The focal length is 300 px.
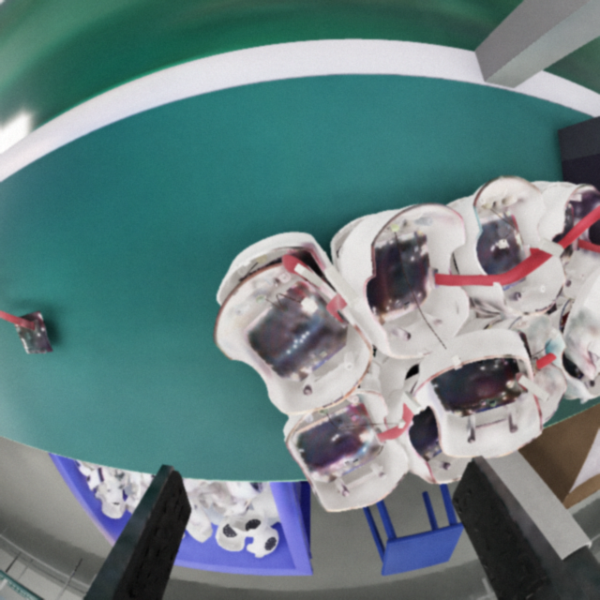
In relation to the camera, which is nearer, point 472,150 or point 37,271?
point 472,150

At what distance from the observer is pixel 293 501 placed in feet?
1.405

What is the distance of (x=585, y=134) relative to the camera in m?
0.163

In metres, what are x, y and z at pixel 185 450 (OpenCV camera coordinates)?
(-0.131, 0.171, 0.295)

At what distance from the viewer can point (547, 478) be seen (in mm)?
558

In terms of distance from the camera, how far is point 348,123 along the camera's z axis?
8.69 inches

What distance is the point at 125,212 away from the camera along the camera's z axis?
24.1 cm

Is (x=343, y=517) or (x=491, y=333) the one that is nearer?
(x=491, y=333)

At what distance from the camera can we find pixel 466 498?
0.248ft

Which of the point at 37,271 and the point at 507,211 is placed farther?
the point at 37,271

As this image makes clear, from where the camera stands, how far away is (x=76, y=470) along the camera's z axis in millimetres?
487

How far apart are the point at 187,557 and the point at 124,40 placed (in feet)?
3.226

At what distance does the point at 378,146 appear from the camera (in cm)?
22.4

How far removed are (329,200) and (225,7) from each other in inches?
9.36

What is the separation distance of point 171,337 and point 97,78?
0.298 metres

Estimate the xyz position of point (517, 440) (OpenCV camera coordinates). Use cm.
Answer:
(13.4, 8.6, 13.7)

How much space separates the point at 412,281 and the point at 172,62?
0.968 feet
